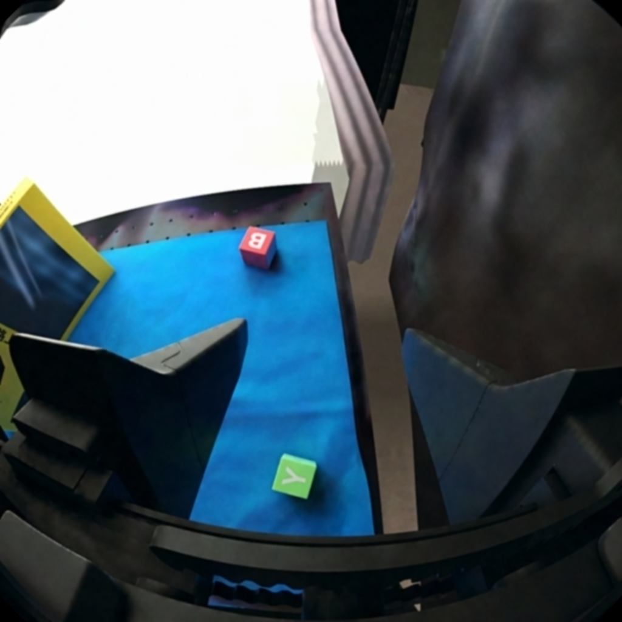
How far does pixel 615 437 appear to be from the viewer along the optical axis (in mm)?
28

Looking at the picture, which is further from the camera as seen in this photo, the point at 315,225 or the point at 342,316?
the point at 315,225

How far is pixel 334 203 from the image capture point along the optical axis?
0.355 m

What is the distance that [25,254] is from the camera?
18.0 cm

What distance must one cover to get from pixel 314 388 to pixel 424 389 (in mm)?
189

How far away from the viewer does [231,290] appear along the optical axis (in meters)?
0.303

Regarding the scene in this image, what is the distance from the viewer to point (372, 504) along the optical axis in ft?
0.745

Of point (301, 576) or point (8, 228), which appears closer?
point (301, 576)

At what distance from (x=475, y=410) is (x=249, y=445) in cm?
23.1

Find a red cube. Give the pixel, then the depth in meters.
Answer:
[262,255], 0.288 meters

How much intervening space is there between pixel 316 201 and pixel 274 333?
0.599 ft

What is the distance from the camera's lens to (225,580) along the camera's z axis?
18.8 cm

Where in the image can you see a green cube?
[293,479]

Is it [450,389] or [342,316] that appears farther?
[342,316]

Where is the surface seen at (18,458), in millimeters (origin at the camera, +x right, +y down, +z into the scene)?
(-55, 27, 29)

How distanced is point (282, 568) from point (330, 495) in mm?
253

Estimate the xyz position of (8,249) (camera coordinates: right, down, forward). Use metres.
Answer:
(-0.279, -0.056, 0.158)

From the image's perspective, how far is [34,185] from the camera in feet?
0.520

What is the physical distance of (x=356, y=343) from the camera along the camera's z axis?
28.7cm
